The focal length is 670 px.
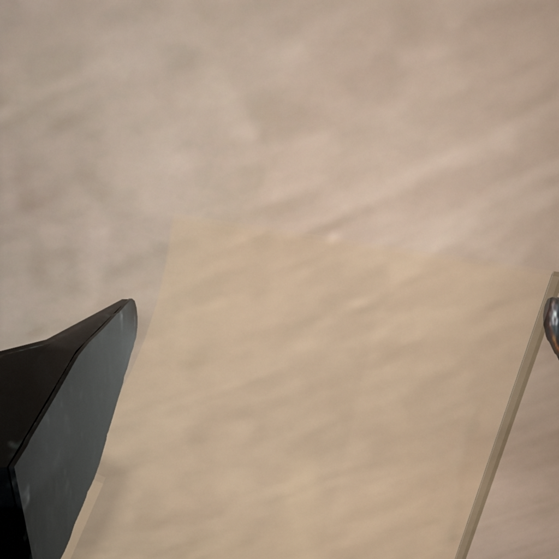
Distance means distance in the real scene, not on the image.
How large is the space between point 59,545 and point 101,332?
33 mm

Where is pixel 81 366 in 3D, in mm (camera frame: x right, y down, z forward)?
(-28, 12, 95)

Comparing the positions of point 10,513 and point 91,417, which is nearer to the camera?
point 10,513

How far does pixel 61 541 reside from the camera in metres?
0.087

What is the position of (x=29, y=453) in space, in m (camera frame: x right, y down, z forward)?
(-0.028, 0.020, 0.076)

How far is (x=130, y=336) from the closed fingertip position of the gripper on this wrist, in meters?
0.041

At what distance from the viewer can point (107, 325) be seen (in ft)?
0.359

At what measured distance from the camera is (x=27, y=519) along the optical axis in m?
0.075

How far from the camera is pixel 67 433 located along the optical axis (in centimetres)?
8.9

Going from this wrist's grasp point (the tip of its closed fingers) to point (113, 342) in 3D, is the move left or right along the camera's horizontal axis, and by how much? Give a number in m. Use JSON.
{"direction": "left", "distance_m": 0.040}

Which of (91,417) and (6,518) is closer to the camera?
(6,518)

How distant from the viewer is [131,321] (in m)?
0.126

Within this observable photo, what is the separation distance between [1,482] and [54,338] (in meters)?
0.032

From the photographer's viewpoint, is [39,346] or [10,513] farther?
[39,346]

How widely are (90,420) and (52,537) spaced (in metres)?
0.020

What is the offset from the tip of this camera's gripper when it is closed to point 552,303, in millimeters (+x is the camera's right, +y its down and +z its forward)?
(39, 0, -9)

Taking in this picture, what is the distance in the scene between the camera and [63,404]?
88 mm

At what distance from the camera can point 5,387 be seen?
0.284 ft

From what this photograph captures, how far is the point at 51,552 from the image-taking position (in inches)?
3.26

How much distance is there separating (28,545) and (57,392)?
18mm

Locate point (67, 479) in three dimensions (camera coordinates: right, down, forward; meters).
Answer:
(-0.028, 0.027, 0.089)

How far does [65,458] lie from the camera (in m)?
0.088
